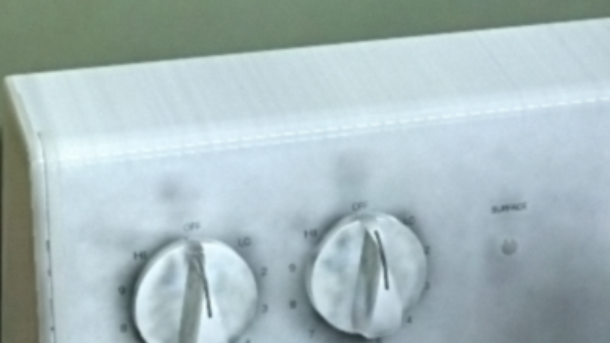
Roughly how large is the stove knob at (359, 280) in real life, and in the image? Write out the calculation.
Real size ~ 5.0 cm
Edges: (331, 323), (399, 222)
Apparent size = sqrt((399 - 331)**2 + (323 - 222)**2) = 122 px
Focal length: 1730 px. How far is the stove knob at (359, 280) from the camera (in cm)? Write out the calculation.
Depth = focal length * real size / apparent size = 1730 * 5.0 / 122 = 70.9 cm
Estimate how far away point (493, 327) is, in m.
0.743
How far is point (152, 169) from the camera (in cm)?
67.9
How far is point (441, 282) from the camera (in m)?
0.730
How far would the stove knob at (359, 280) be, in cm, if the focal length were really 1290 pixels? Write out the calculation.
Depth = focal length * real size / apparent size = 1290 * 5.0 / 122 = 52.9 cm
